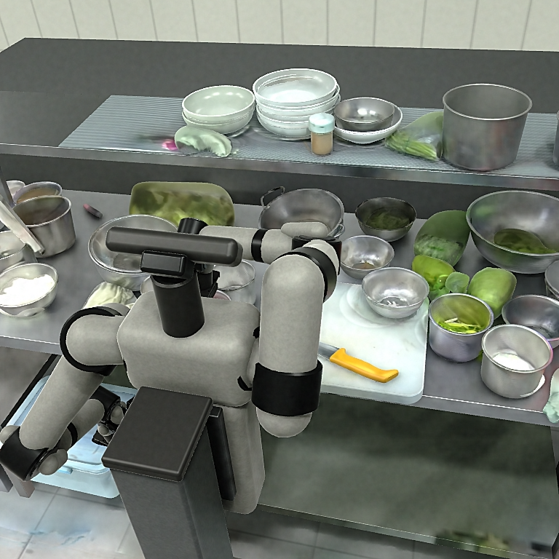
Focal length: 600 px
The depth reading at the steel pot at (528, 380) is 123 cm.
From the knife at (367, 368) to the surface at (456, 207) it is 149 cm.
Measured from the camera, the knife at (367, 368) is 129 cm away.
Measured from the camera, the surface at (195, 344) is 82 cm away.
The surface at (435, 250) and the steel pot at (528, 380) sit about 48 cm from each other.
